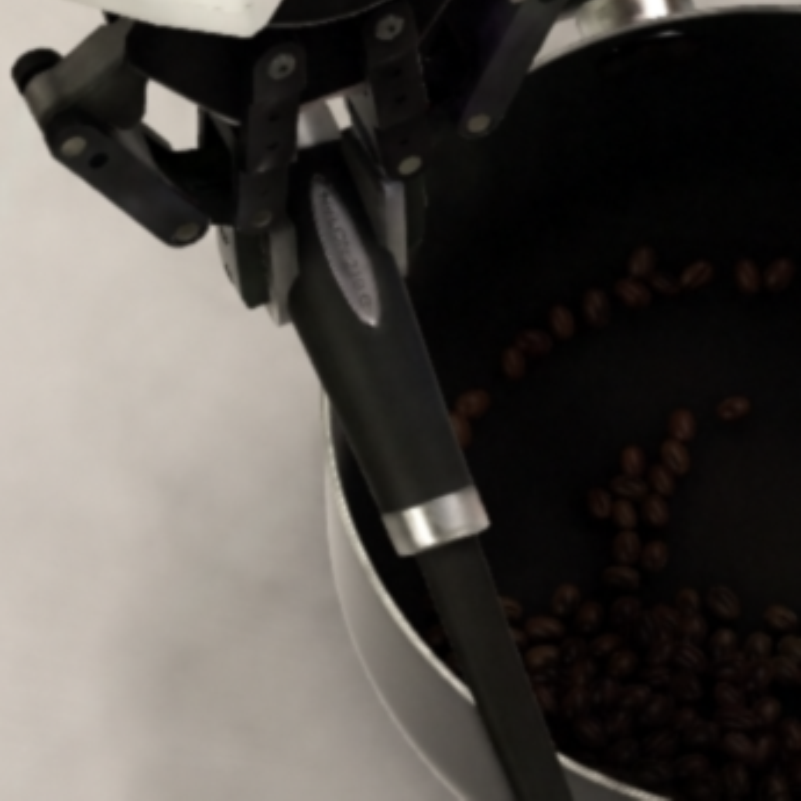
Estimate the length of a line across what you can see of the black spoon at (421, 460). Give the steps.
Physical size ≈ 2.3 cm
Opposite edges: (367, 480), (459, 447)
Size in pixels = √((459 - 367)² + (480 - 447)²) = 98 px
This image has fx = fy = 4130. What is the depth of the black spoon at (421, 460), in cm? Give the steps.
Depth = focal length × physical size / size in pixels = 4130 × 2.3 / 98 = 96.9 cm
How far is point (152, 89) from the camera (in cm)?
127.1
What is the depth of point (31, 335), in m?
1.23
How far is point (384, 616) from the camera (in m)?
1.07
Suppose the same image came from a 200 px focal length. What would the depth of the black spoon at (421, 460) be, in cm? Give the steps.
Depth = focal length × physical size / size in pixels = 200 × 2.3 / 98 = 4.7 cm
